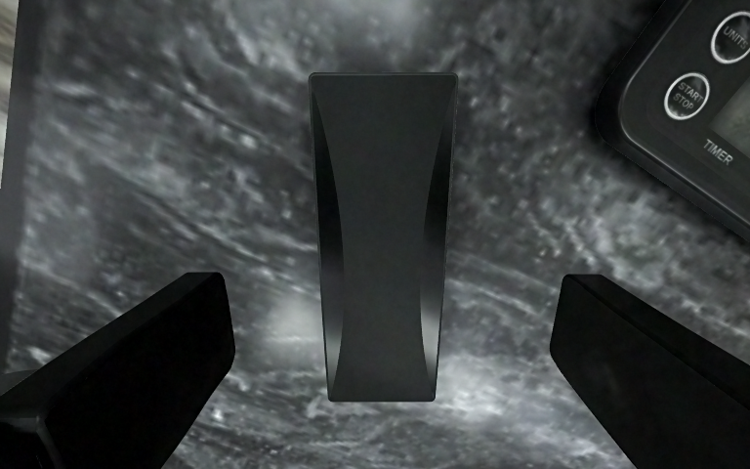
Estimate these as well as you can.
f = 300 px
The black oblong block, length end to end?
End to end, the black oblong block spans about 11.7 cm.
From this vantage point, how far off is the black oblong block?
The distance between the lens and the black oblong block is 9.6 cm.
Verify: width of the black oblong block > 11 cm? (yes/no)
no
